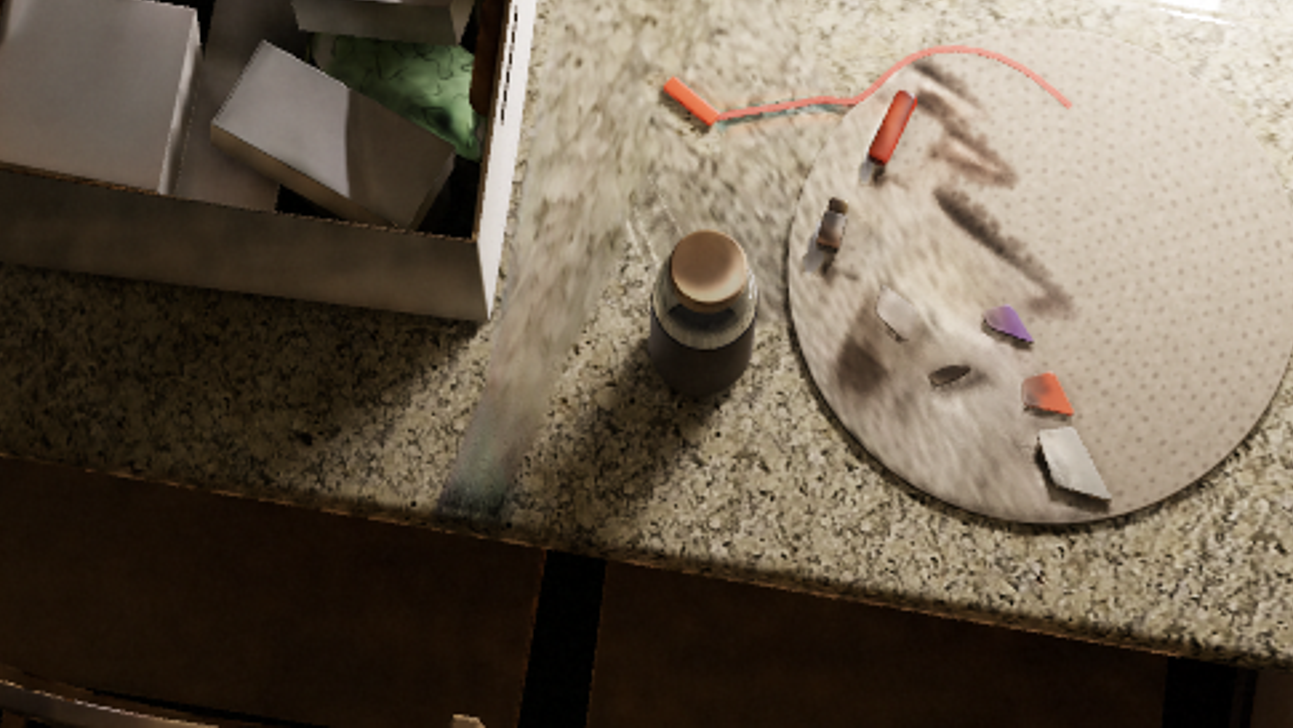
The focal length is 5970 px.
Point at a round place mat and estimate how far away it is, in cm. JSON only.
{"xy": [1179, 233], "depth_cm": 460.0}
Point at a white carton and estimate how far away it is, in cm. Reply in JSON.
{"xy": [342, 137], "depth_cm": 440.2}
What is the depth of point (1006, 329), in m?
4.571
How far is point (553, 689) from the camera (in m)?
5.499
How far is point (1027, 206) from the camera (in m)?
4.605
